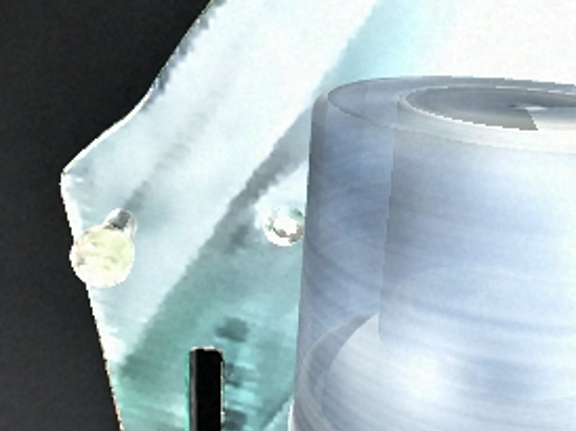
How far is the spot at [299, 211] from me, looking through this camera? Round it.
20 cm
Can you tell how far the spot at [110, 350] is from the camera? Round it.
21 cm
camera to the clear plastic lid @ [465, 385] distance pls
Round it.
9 cm
